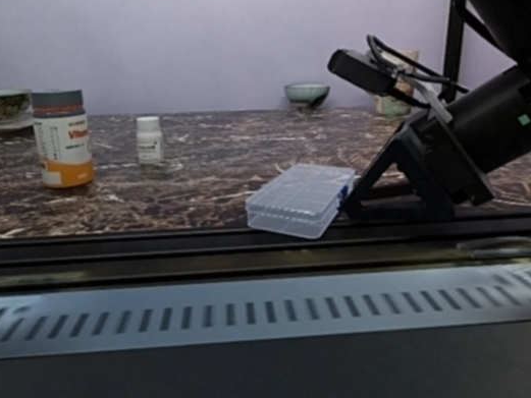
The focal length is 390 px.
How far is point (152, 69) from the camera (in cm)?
100.6
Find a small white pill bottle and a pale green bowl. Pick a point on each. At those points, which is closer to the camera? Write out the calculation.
Small white pill bottle: pixel (146, 154), depth ≈ 50.6 cm
Pale green bowl: pixel (315, 92), depth ≈ 92.5 cm
Compare the depths: 50.6 < 92.5
Closer to the camera: small white pill bottle
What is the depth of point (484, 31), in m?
0.267
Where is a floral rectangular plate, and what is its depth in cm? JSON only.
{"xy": [25, 121], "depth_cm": 83.4}
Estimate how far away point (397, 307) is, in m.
0.207
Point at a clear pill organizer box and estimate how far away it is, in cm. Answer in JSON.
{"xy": [298, 187], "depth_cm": 34.1}
